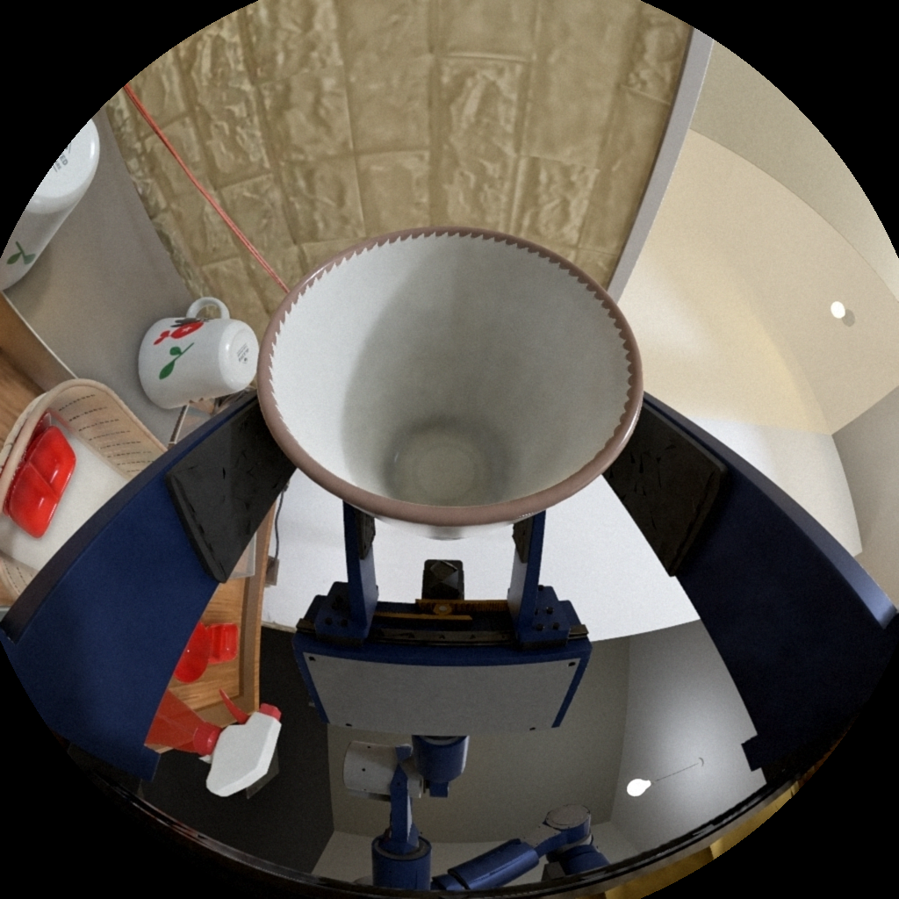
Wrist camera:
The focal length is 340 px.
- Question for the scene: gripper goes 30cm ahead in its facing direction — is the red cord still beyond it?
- no
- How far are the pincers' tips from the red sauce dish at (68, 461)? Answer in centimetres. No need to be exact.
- about 34cm
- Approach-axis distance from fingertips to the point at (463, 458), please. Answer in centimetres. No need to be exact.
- about 4cm
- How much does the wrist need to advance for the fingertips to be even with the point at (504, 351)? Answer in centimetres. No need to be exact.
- about 3cm
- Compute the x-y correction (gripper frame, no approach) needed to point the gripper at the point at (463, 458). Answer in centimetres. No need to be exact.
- right by 1cm and down by 4cm
